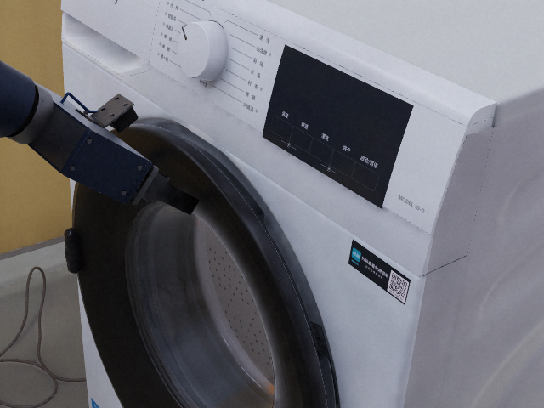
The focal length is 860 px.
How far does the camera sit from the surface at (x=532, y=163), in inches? 27.1 inches.
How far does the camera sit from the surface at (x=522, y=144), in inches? 26.2 inches.
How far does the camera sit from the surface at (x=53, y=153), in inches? 27.5 inches.
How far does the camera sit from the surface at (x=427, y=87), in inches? 25.2 inches.
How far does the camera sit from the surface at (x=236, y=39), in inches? 31.0 inches.
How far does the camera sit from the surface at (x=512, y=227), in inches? 28.3 inches.
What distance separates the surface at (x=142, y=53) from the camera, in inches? 35.6 inches.
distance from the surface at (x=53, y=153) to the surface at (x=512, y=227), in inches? 15.1 inches.
